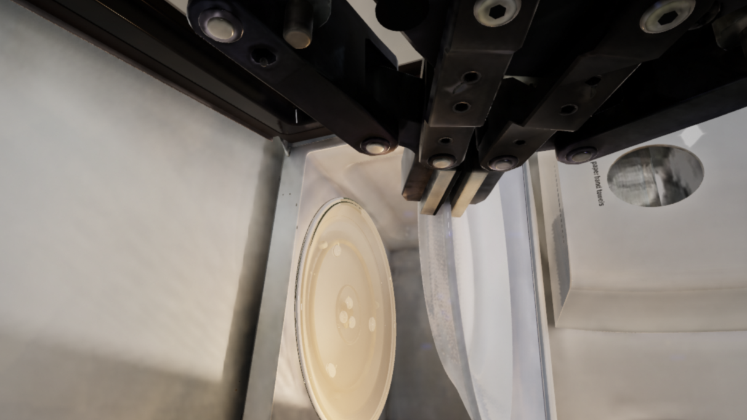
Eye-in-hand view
With respect to the gripper, is the microwave turntable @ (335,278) located on the left or on the right?
=> left
Approach-axis distance from fingertips to the microwave turntable, please.
=> 33.1 cm
